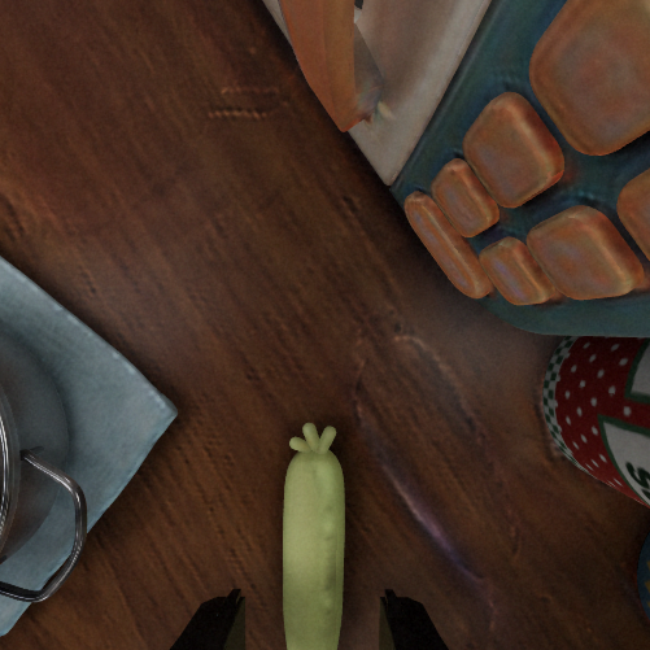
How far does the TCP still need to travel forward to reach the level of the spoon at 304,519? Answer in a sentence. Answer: The forward distance from the fingertips along the gripper's axis to the spoon is 0.6 cm.
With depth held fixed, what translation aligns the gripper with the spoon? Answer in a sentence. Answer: Along its own axes, the gripper should go toward the spoon by 0.3 cm left and 3.2 cm up.
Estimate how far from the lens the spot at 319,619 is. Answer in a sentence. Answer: The depth of the spot at 319,619 is 12.1 cm.
